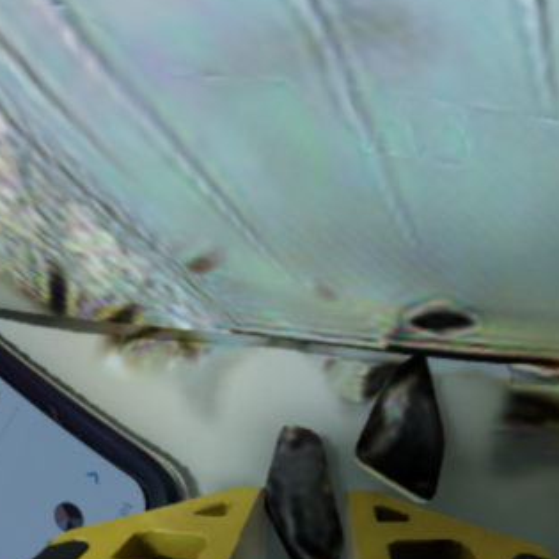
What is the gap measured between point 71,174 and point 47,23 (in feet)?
0.071

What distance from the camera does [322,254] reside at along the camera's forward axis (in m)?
0.067

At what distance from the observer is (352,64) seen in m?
0.042

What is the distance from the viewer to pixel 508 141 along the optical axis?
0.147 ft

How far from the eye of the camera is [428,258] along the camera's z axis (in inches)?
2.48

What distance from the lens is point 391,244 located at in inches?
2.44

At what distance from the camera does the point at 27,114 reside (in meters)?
0.050

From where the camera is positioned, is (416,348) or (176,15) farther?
(416,348)

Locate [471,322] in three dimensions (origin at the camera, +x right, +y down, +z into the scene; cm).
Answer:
(2.8, 0.6, 7.4)

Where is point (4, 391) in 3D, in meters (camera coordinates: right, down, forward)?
(-0.058, 0.023, 0.099)

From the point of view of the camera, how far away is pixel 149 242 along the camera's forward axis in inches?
2.81

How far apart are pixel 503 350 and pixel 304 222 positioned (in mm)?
42

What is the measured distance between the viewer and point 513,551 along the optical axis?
0.057 meters

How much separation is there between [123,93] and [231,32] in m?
0.013

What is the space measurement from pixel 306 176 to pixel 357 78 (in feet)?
0.045

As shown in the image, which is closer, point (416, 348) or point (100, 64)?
point (100, 64)

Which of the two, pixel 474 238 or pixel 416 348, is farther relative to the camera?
pixel 416 348
